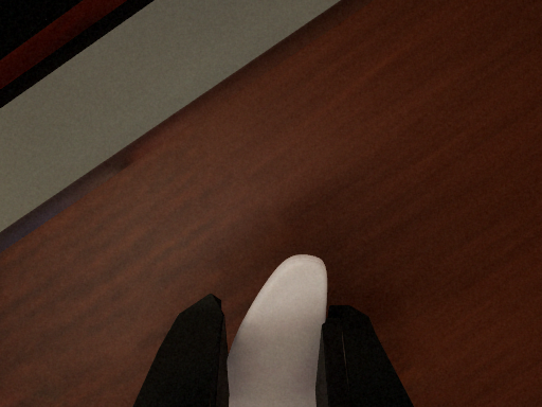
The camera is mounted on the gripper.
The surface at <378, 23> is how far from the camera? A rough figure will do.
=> 6 in, roughly.
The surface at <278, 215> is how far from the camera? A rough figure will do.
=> 6 in, roughly.
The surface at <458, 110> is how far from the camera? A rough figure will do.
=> 6 in, roughly.
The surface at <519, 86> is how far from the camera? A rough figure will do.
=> 6 in, roughly.
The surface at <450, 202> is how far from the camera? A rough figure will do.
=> 6 in, roughly.
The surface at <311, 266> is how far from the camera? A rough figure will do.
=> 3 in, roughly.
